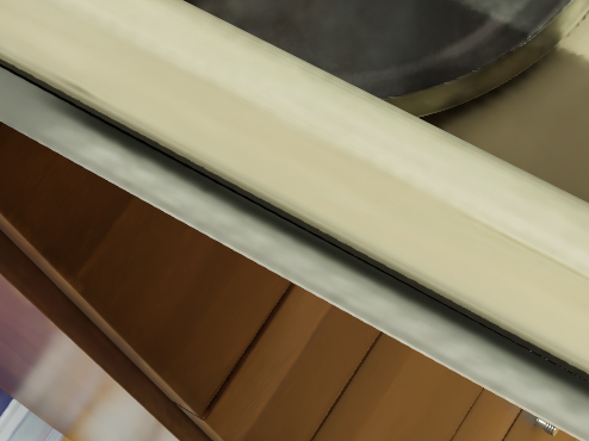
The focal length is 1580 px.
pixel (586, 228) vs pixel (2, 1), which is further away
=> pixel (2, 1)
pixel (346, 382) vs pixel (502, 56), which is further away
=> pixel (346, 382)
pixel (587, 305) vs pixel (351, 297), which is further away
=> pixel (351, 297)
